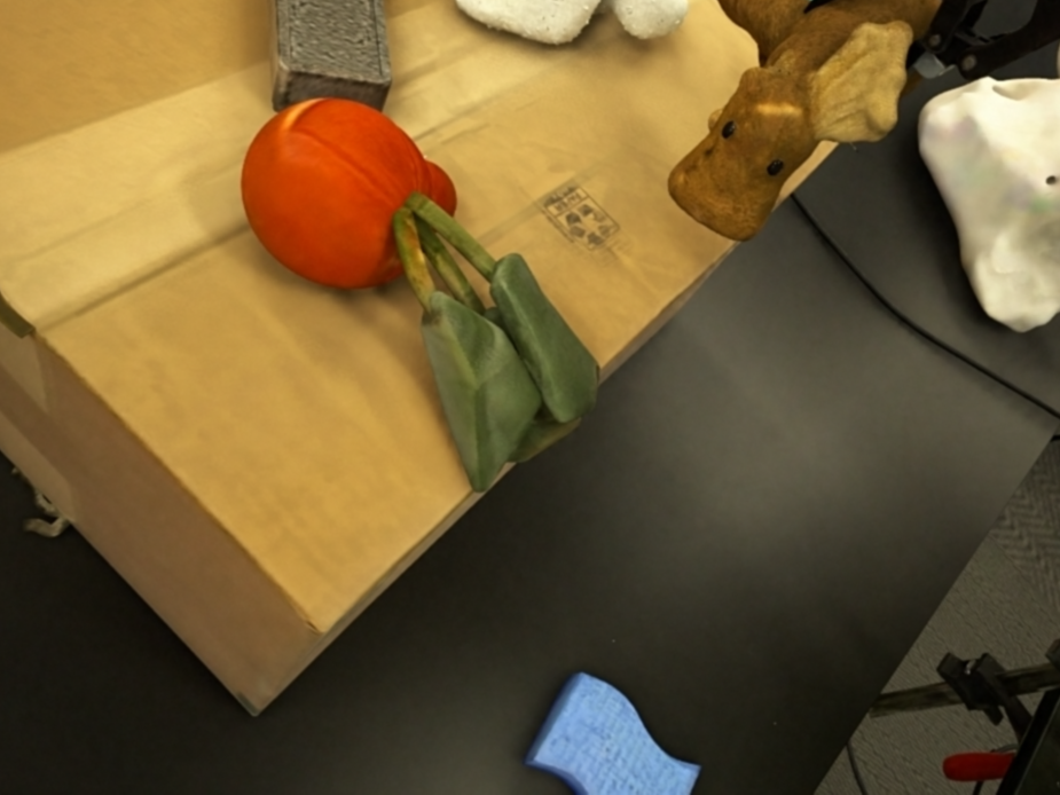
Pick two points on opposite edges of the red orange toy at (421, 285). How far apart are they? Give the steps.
True size ≈ 17.3 cm
Opposite edges: (275, 115), (555, 440)
Size in the image = sqrt((555 - 275)^2 + (440 - 115)^2) = 429 px
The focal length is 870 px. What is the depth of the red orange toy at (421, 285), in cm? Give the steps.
Depth = focal length * true size / size in the image = 870 * 17.3 / 429 = 35.1 cm
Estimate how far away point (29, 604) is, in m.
0.495
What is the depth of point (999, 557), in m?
1.885
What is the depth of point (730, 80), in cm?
57.6
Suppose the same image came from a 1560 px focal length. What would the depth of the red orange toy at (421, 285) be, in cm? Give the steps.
Depth = focal length * true size / size in the image = 1560 * 17.3 / 429 = 62.9 cm
